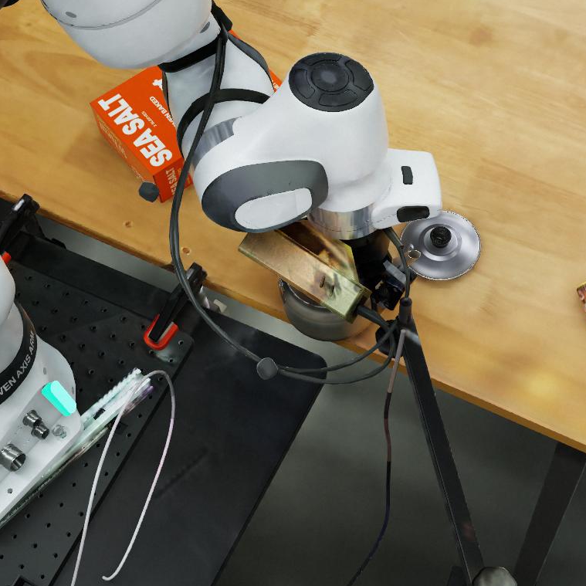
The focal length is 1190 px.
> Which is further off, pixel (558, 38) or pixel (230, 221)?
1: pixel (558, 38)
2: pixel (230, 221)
1
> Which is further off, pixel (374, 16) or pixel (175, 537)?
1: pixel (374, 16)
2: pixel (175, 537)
1
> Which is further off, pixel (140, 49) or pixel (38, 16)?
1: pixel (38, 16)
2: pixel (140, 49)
1
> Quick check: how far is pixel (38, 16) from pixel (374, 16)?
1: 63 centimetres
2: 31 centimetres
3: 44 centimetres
3
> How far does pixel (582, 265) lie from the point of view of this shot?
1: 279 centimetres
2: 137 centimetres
2
